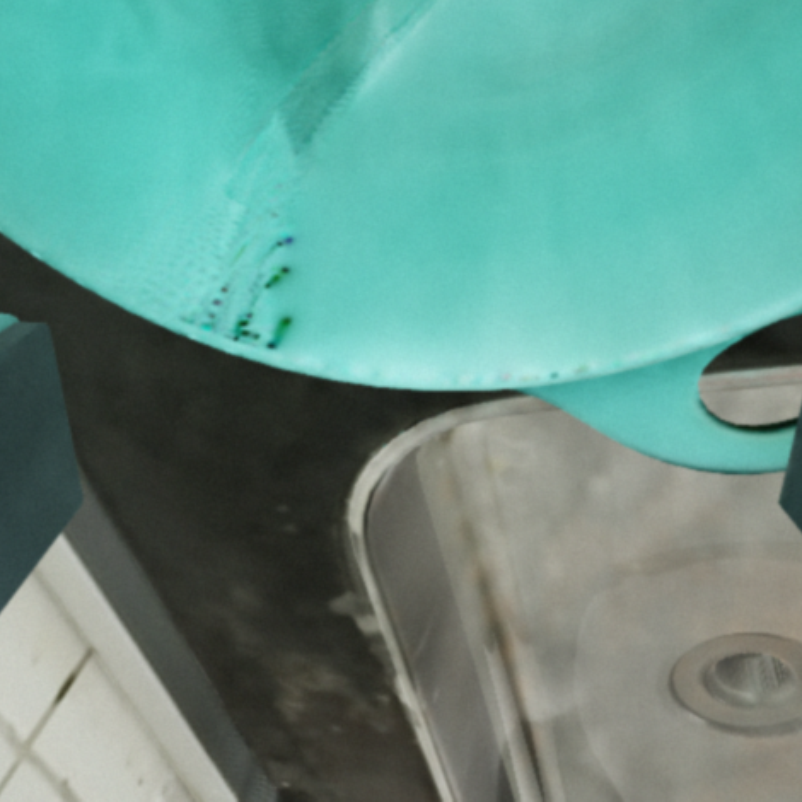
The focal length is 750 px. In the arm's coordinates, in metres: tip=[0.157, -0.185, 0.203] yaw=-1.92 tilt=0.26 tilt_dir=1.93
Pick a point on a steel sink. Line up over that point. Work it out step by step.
Steel sink: pixel (401, 516)
Spot straight below the gripper: (519, 148)
Offset right in the picture ≈ -0.045 m
Offset up in the picture ≈ -0.194 m
Picture right, in the arm's axes = (cos(yaw), sin(yaw)) = (cos(-1.92), sin(-1.92)) = (-0.342, -0.940)
Picture up, in the arm's axes = (-sin(yaw), cos(yaw)) = (0.940, -0.342)
Move = offset right · picture right + offset up · picture up = -0.045 · (-0.342, -0.940) + (-0.194) · (0.940, -0.342) = (-0.167, 0.109) m
Target = tip + move = (0.157, -0.185) + (-0.167, 0.109) = (-0.010, -0.076) m
Distance to move = √((-0.167)² + 0.109²) = 0.199 m
Lined up already (within 0.02 m)? 0.199 ≥ 0.02, so no
